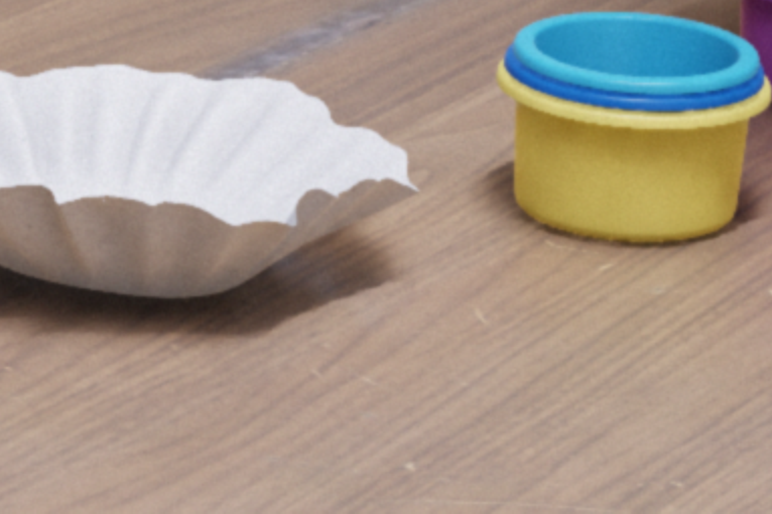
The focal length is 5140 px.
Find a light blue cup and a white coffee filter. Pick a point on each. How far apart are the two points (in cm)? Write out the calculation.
Light blue cup: at (627, 59), depth ~ 166.1 cm
White coffee filter: at (154, 166), depth ~ 161.3 cm
Gap in the image plane ~ 15.4 cm
Depth gap = 166.1 - 161.3 = 4.8 cm
Straight-line distance = sqrt(gap in the image plane**2 + depth gap**2) = sqrt(15.4**2 + 4.8**2) = 16.1 cm
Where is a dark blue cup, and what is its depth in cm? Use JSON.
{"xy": [601, 95], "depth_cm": 159.1}
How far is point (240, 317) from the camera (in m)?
1.526
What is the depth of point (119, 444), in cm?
142.2
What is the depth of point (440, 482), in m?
1.410
